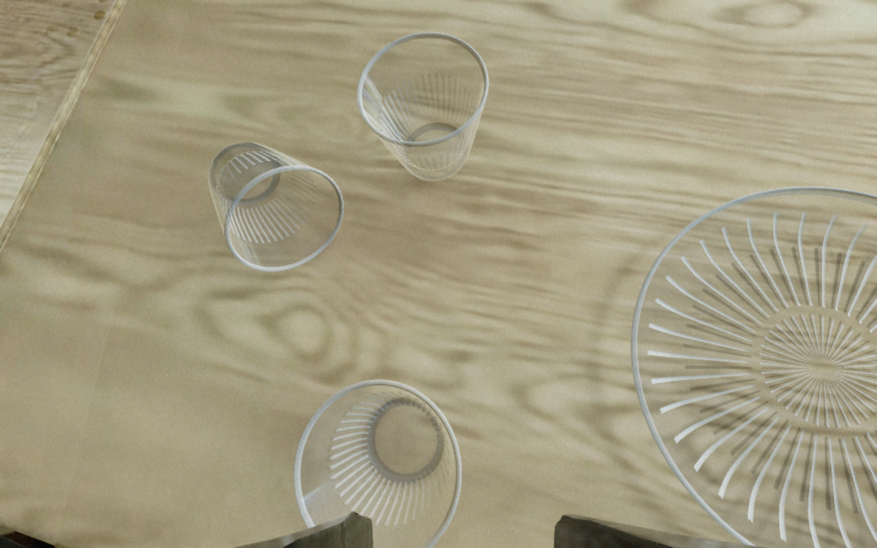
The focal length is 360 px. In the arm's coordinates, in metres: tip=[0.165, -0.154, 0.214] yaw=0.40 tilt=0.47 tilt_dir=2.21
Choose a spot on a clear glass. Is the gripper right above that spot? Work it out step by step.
Clear glass: at (406, 83)
Spot straight below the gripper: (473, 413)
Gap right in the image ≈ -0.046 m
Gap up in the image ≈ 0.244 m
Image right, in the arm's axes = (cos(yaw), sin(yaw)) = (cos(0.40), sin(0.40)) = (0.921, 0.389)
Image up, in the arm's axes = (-sin(yaw), cos(yaw)) = (-0.389, 0.921)
Move = gap right × image right + gap up × image up = -0.046 × (0.921, 0.389) + 0.244 × (-0.389, 0.921) = (-0.137, 0.207) m
Goal = tip + move = (0.165, -0.154) + (-0.137, 0.207) = (0.028, 0.053) m
Length of the move = √((-0.137)² + 0.207²) = 0.248 m
Lined up (within 0.02 m)? 0.248 ≥ 0.02, so no
